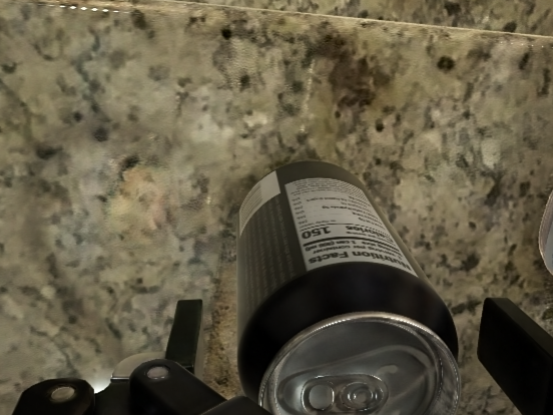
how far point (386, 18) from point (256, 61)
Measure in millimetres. about 145 mm
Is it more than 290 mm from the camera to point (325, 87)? no
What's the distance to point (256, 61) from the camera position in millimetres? about 224 mm
